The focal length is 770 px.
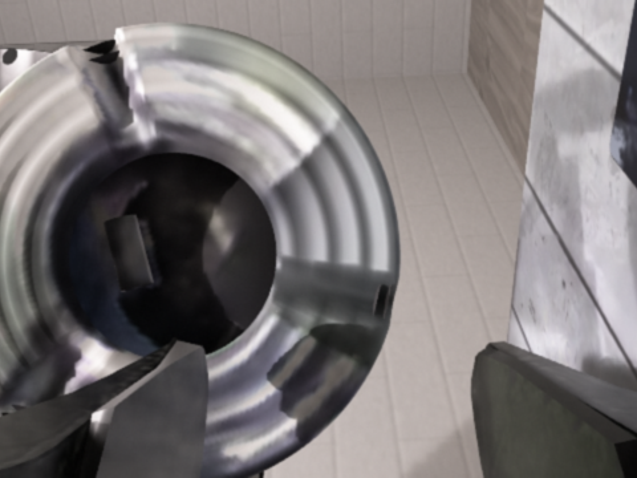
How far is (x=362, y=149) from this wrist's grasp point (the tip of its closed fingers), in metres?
0.04

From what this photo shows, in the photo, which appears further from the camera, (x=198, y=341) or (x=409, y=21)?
(x=409, y=21)

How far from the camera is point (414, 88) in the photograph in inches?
76.68

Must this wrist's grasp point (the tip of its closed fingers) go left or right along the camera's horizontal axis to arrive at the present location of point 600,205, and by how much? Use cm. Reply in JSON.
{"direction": "right", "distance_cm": 11.2}

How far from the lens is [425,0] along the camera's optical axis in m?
1.92

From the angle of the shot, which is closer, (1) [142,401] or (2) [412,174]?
(1) [142,401]

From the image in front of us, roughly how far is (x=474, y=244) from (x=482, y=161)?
32.4 centimetres

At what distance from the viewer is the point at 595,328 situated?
325 millimetres

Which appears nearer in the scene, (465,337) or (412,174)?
(465,337)

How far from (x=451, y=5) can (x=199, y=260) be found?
190.1cm

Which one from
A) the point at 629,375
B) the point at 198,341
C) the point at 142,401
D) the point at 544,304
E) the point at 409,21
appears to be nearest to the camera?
the point at 142,401

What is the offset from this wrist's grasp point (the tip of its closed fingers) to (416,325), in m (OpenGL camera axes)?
(0.142, -0.113, -1.017)

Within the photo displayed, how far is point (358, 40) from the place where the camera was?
1.97m

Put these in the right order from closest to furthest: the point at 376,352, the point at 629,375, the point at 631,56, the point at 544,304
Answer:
the point at 376,352 < the point at 631,56 < the point at 629,375 < the point at 544,304

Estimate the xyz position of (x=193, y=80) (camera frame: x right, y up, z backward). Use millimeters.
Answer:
(-24, 30, -144)

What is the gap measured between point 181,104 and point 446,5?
1.91 m

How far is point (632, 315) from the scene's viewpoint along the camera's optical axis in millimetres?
285

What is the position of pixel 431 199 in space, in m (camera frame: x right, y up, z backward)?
(0.216, 0.074, -1.460)

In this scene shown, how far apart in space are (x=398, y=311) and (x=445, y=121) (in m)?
0.72

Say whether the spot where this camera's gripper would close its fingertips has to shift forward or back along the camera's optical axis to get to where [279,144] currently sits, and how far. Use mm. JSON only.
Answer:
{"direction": "forward", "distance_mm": 20}

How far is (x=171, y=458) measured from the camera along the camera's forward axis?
0.331 ft

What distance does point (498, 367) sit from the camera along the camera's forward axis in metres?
0.11

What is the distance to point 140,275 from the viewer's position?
0.506 ft

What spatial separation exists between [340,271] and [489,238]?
1229mm

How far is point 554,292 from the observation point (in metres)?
0.38

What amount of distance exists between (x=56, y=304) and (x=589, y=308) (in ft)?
0.82

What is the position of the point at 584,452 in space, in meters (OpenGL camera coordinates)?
(0.026, -0.021, -0.075)
